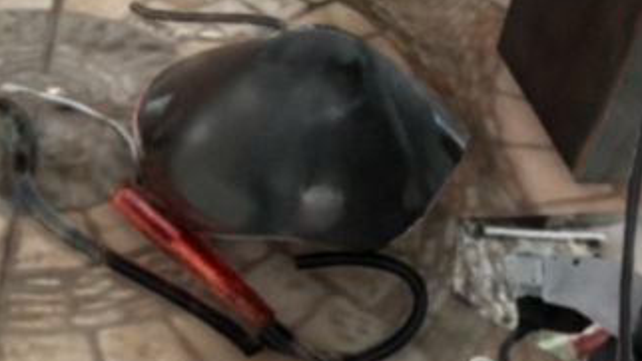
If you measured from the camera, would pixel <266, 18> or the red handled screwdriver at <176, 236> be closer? the red handled screwdriver at <176, 236>
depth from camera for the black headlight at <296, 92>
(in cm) 69.7 cm
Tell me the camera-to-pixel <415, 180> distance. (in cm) 73.8 cm
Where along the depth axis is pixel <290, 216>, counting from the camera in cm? 70.5 cm
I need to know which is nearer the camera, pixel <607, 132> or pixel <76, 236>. pixel <76, 236>
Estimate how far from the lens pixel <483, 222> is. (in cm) 83.6 cm
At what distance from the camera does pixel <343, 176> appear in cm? 70.4 cm
